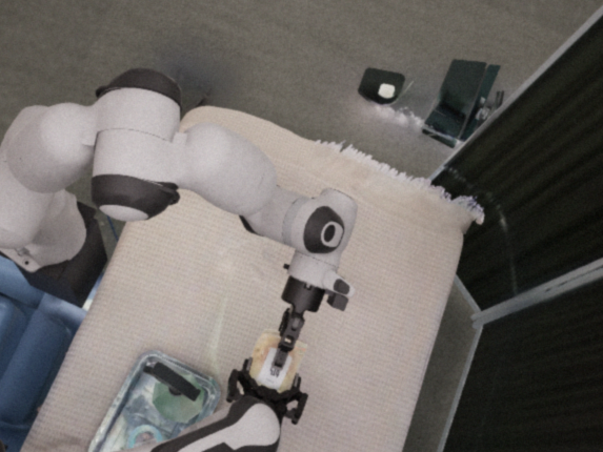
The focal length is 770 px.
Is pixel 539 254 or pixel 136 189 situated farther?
pixel 539 254

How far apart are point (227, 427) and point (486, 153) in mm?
1149

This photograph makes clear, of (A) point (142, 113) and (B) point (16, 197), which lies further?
(B) point (16, 197)

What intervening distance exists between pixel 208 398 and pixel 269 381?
21.1 centimetres

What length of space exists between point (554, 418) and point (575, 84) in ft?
2.387

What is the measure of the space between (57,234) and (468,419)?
130.5 centimetres

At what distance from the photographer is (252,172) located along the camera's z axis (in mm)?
1102

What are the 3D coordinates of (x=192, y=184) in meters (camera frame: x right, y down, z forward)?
(-0.153, -0.058, 1.075)

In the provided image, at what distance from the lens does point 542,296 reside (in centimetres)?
205.5

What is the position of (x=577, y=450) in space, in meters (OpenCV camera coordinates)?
(0.553, 0.451, 1.544)

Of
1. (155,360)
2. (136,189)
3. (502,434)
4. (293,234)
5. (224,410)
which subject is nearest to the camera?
(136,189)

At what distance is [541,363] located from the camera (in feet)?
6.201

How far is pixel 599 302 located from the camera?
68.48 inches

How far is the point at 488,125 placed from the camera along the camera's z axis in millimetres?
1907

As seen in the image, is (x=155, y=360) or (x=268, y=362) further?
(x=155, y=360)

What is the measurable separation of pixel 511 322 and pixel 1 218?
1489 millimetres

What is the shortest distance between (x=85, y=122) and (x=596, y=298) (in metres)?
1.240

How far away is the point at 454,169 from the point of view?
215.5cm

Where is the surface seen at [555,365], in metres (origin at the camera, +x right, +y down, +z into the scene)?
(0.597, 0.328, 1.811)

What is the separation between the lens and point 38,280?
70.58 inches

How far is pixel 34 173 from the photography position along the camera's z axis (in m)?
1.112

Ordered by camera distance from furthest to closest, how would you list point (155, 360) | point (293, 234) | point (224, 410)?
point (155, 360) → point (293, 234) → point (224, 410)

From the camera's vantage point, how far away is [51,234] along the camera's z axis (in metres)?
1.462
